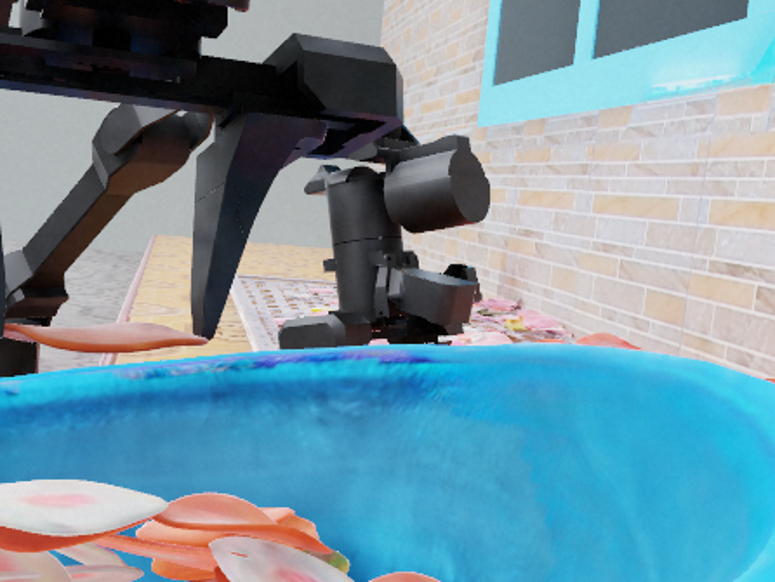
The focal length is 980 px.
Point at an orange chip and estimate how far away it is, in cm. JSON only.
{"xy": [115, 334], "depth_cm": 29.3}
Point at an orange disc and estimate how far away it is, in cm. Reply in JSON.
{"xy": [216, 509], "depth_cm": 36.7}
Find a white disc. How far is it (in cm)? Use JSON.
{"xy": [65, 506], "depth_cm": 31.4}
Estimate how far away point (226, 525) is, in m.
0.322
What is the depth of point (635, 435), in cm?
32.2
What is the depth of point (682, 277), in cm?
143.5
